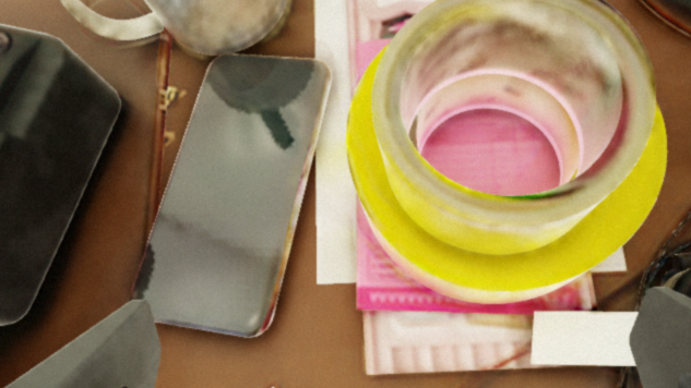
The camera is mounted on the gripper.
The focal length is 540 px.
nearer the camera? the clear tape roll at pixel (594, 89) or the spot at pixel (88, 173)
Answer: Pretty sure it's the clear tape roll at pixel (594, 89).
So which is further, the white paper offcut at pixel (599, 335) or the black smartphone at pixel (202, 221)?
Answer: The black smartphone lies farther out.
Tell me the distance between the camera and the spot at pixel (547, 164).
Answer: 27.4 cm from the camera.
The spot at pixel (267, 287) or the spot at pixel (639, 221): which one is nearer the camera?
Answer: It's the spot at pixel (639, 221).
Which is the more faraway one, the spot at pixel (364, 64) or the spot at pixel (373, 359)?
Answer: Probably the spot at pixel (364, 64).
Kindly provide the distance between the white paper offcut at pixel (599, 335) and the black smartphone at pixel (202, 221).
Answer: Somewhere around 19.9 cm.
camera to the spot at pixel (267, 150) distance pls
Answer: Its depth is about 29.5 cm.
